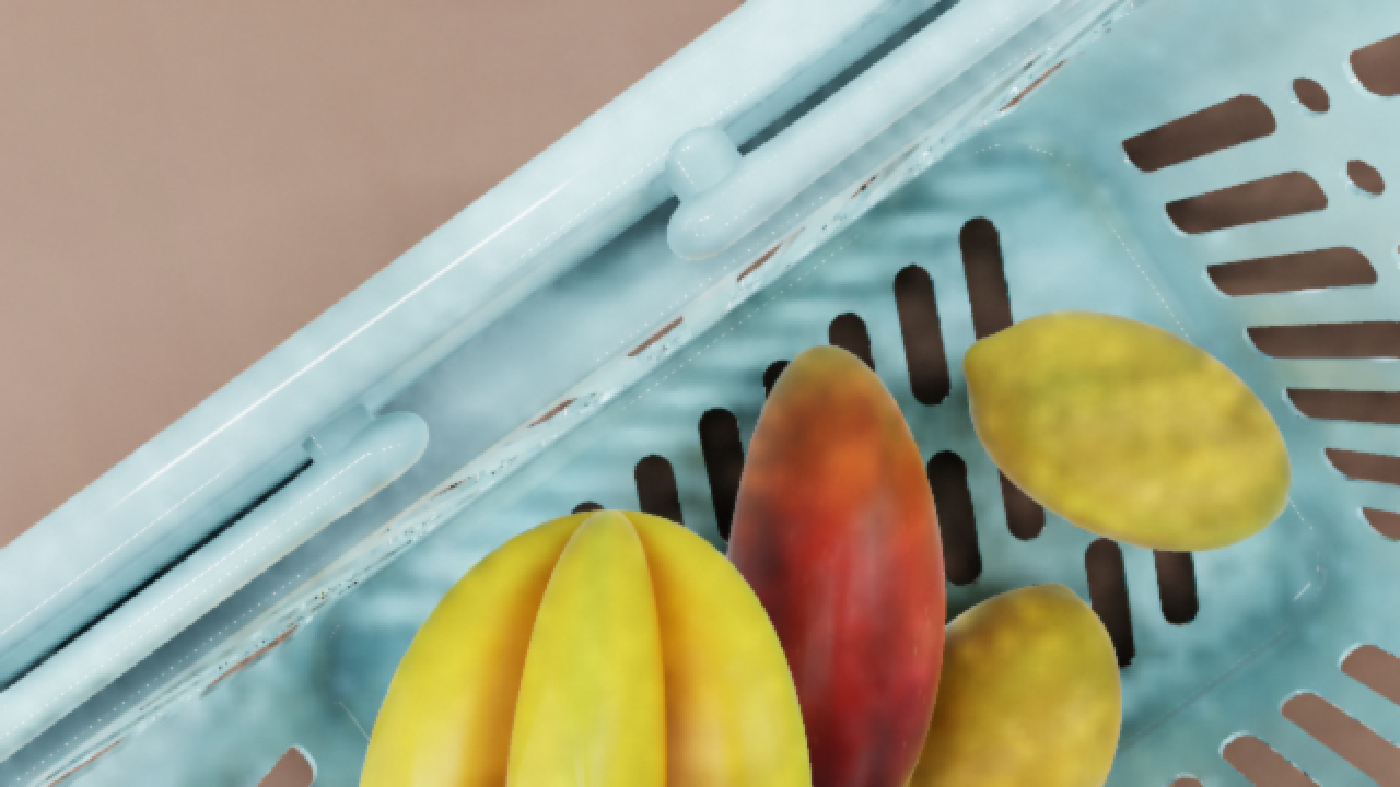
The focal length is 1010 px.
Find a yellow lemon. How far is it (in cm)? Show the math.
Location: (1055, 414)
Opposite edges: (966, 350), (1283, 509)
Span in pixels = √((1283 - 966)² + (509 - 350)²) = 355 px
Physical span ≈ 8.2 cm
Depth = focal length × physical span / span in pixels = 1010 × 8.2 / 355 = 23.3 cm
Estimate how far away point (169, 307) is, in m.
0.273
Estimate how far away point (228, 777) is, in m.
0.228
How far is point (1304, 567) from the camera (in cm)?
28.9
